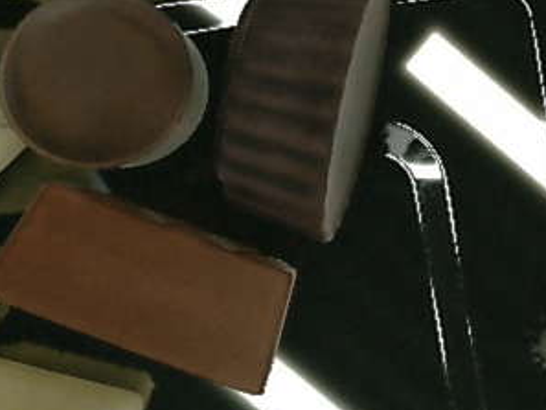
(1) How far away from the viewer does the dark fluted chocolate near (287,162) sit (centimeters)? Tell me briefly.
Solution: Close to 8.7 cm.
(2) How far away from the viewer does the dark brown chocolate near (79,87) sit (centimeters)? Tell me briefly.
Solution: Close to 9.5 cm.
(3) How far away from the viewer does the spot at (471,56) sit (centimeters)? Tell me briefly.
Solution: Close to 10.7 cm.
